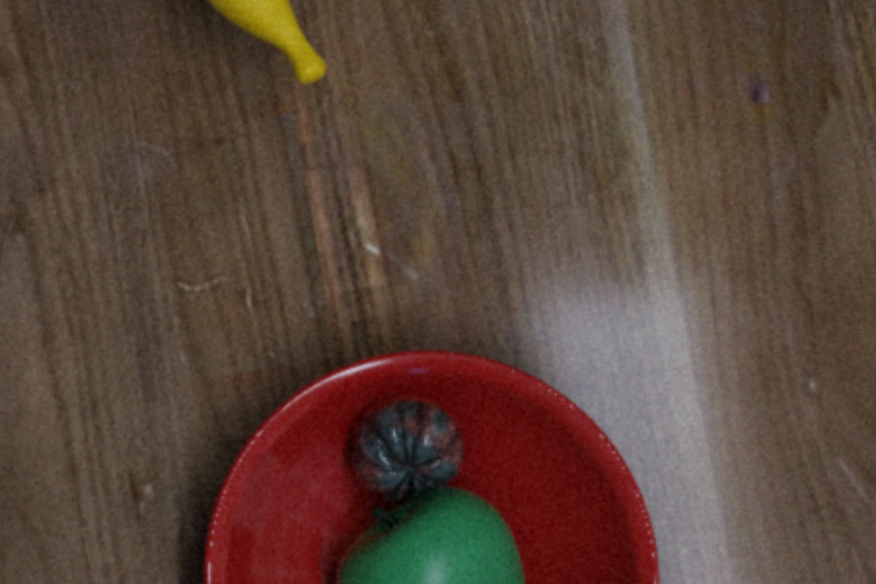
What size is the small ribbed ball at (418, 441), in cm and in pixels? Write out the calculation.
Actual size ≈ 4.1 cm
Opposite edges: (354, 467), (457, 426)
Size in the image = sqrt((457 - 354)^2 + (467 - 426)^2) = 111 px
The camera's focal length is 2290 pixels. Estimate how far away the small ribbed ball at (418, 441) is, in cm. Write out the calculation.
Depth = focal length * actual size / size in the image = 2290 * 4.1 / 111 = 84.6 cm
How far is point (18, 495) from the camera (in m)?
0.905
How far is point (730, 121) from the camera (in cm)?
92.1
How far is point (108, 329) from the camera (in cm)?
91.9
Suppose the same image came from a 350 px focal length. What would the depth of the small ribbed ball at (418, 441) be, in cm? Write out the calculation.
Depth = focal length * actual size / size in the image = 350 * 4.1 / 111 = 12.9 cm
